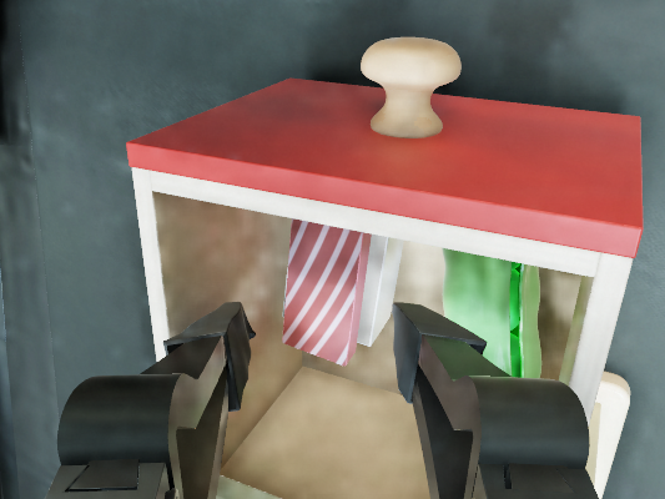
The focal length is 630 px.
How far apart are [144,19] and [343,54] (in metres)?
0.087

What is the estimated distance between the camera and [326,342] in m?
0.218

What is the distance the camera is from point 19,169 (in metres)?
0.317

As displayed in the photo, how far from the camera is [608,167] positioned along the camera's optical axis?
0.463ft

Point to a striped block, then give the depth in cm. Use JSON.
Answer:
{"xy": [337, 296], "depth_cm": 20.8}

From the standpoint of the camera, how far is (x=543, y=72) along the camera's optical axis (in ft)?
0.653

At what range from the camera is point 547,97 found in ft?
0.661

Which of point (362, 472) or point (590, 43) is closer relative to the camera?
point (590, 43)

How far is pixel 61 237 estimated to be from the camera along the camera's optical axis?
0.323 metres

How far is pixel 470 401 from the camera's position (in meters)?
0.120

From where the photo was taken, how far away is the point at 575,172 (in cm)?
13.7

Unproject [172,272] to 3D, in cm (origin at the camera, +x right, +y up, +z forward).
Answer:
(-4.3, -0.6, 16.9)

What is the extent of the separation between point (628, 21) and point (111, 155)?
0.214 m

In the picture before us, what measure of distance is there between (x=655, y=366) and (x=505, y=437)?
0.138 m

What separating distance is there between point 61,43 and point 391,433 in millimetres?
214

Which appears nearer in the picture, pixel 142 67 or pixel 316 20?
pixel 316 20

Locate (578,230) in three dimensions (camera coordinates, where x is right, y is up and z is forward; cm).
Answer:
(4.5, 0.4, 11.6)

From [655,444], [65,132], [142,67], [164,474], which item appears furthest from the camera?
[65,132]
